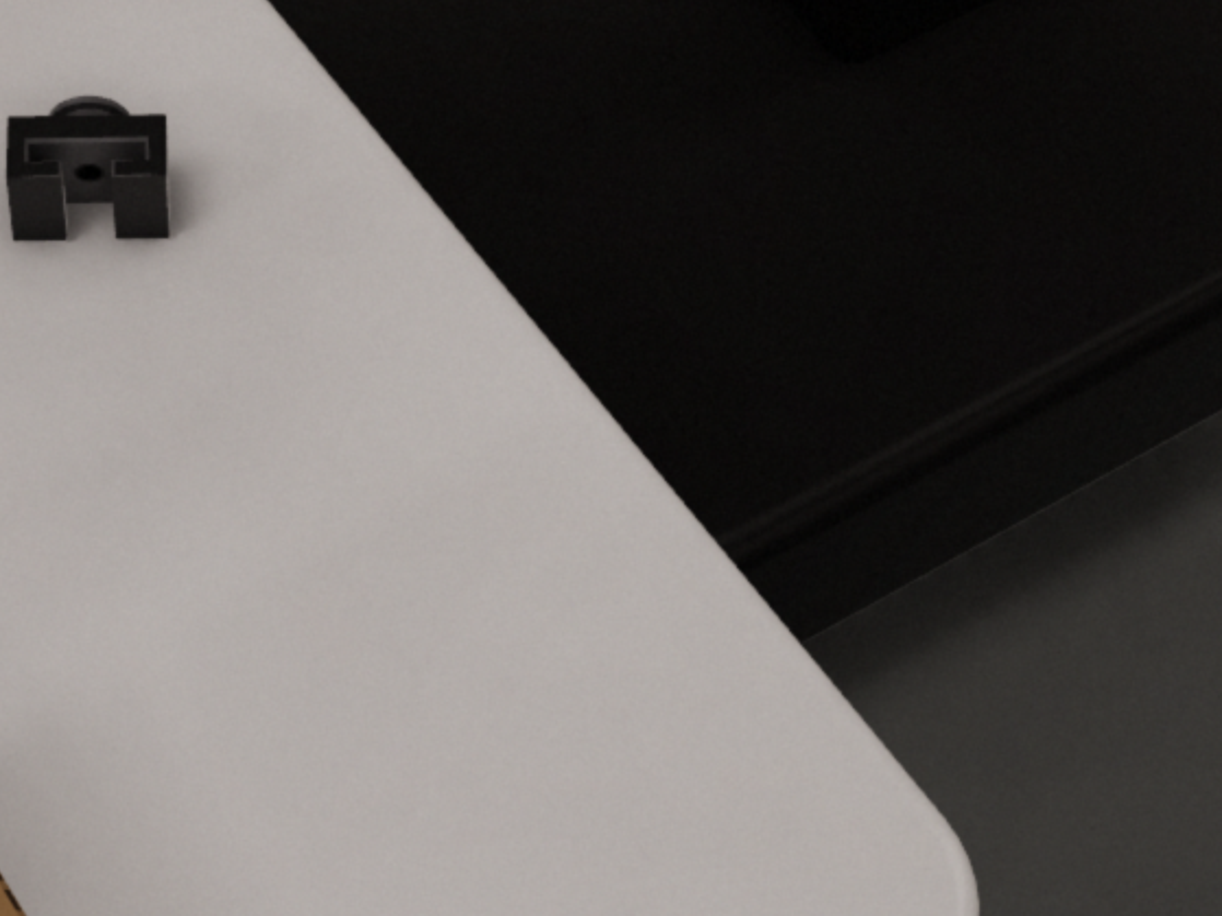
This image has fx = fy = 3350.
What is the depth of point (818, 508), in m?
1.578
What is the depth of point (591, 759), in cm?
87.5
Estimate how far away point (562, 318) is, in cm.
162.3
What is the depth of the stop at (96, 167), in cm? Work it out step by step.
Real span ≈ 4.4 cm
Opposite edges: (6, 169), (167, 166)
Span in pixels = √((167 − 6)² + (169 − 166)²) = 161 px
Distance from the camera = focal length × real span ÷ span in pixels = 3350 × 4.4 ÷ 161 = 91.6 cm
